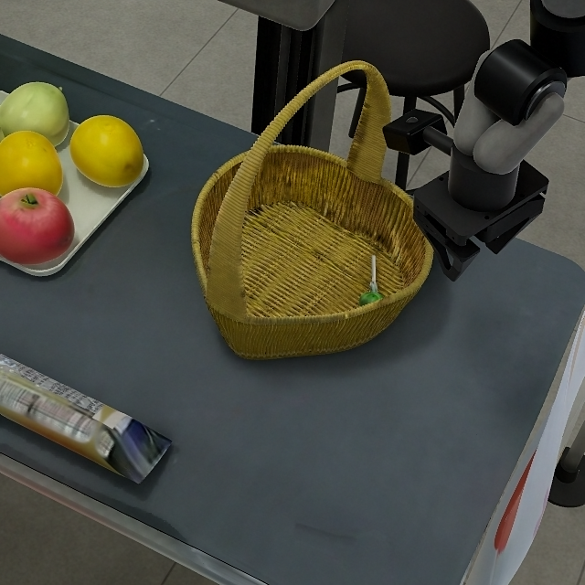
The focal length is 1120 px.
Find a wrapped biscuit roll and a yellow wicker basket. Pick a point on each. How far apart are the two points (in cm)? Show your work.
Wrapped biscuit roll: at (79, 430), depth ≈ 104.8 cm
Yellow wicker basket: at (283, 292), depth ≈ 122.2 cm
Offset in the image plane ≈ 23.0 cm
Depth offset = 122.2 - 104.8 = 17.4 cm
Total distance = sqrt(offset in the image plane^2 + depth offset^2) = sqrt(23.0^2 + 17.4^2) = 28.8 cm
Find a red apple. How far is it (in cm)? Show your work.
Position in the image: (37, 224)
Edges: (37, 188), (37, 265)
Size in the image = 265 - 188 = 77 px
True size ≈ 8.2 cm
Distance from the camera = focal length * true size / size in the image = 1120 * 8.2 / 77 = 119.3 cm
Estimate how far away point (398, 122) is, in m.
1.00
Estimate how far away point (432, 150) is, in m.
2.48
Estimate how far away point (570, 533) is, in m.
1.90
